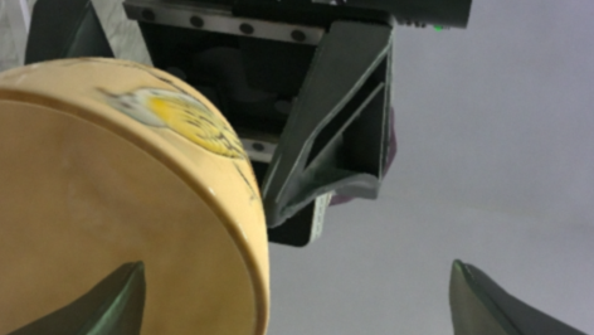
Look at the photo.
- the point at (66, 151) camera depth: 25.1 centimetres
- Euclidean the point at (344, 190)–the point at (292, 156): 10.5 centimetres
- which nearer the point at (53, 307) vs the point at (345, 189): the point at (53, 307)
- est. distance the point at (66, 151) to the point at (345, 189): 12.9 centimetres
- farthest of the point at (532, 163) and the point at (344, 190): the point at (532, 163)
